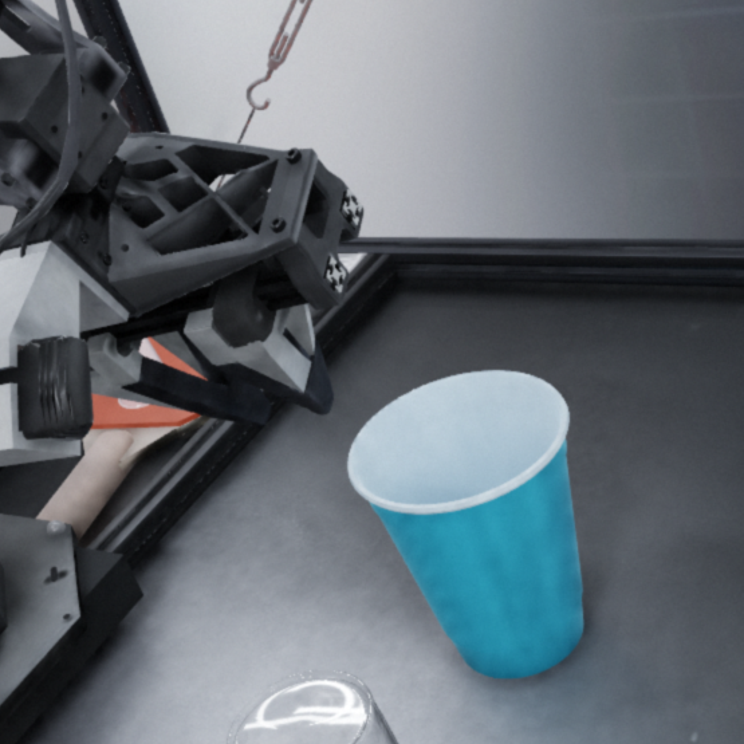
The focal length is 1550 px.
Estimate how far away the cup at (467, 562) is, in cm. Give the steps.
Physical size ≈ 13.1 cm
Edges: (453, 375), (476, 671)
Size in the image = √((476 - 453)² + (671 - 375)²) = 297 px
Depth = focal length × physical size / size in the image = 1550 × 13.1 / 297 = 68.4 cm
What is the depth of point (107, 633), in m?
0.779
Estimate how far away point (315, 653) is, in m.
0.740
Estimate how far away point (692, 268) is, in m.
0.902
